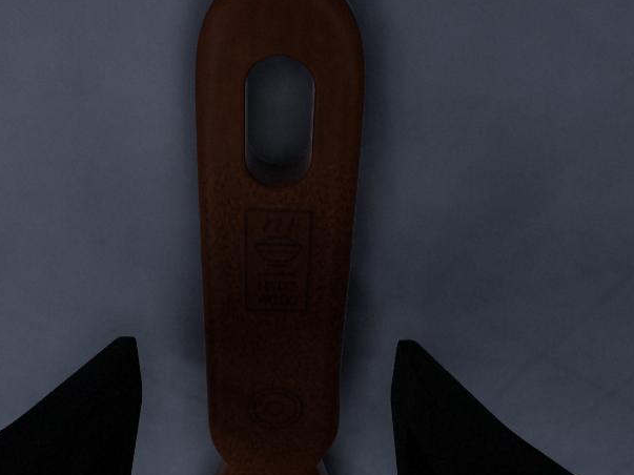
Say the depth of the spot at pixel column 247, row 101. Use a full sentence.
The camera's distance to the spot at pixel column 247, row 101 comes out to 10.1 cm.
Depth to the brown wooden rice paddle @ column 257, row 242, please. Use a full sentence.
From the look of it, the brown wooden rice paddle @ column 257, row 242 is 10.4 cm from the camera.
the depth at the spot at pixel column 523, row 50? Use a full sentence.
The camera depth at the spot at pixel column 523, row 50 is 10.0 cm.
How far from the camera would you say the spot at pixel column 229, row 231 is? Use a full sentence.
The spot at pixel column 229, row 231 sits 10.3 cm from the camera.
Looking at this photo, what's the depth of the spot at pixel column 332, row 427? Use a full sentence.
In this image, the depth of the spot at pixel column 332, row 427 is roughly 12.8 cm.
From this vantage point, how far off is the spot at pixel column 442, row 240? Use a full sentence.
Measured from the camera, the spot at pixel column 442, row 240 is 11.7 cm away.
